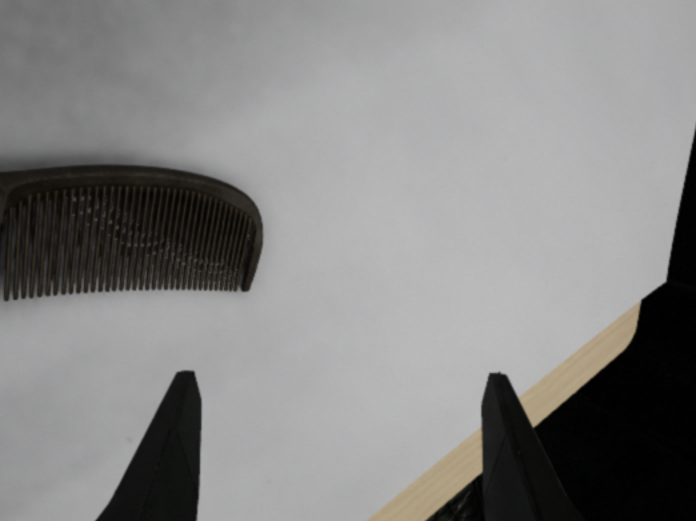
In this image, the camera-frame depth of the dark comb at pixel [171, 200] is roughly 8 inches.
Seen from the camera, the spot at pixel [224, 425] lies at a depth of 11 inches.
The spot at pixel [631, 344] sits 58 inches from the camera.
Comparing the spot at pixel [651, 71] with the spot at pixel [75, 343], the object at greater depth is the spot at pixel [651, 71].
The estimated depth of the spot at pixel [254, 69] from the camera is 9 inches.
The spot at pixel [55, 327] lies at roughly 8 inches from the camera.
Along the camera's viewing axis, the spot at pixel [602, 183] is 16 inches out.
